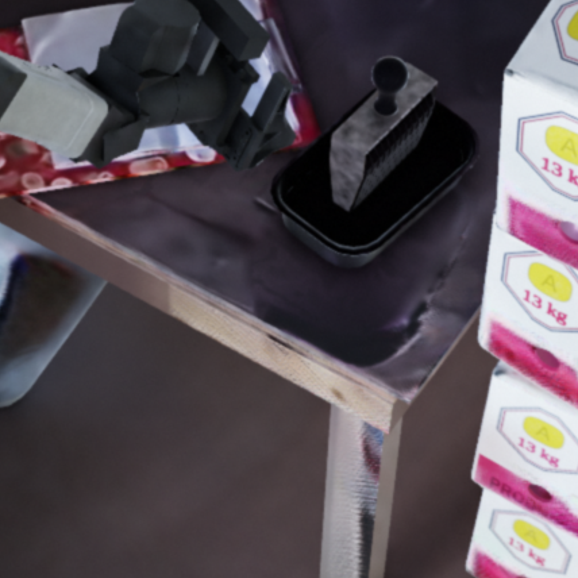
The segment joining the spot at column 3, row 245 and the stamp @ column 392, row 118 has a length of 0.5m.
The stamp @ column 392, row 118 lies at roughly 2.3m from the camera.
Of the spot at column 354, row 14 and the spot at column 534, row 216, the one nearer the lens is the spot at column 534, row 216.
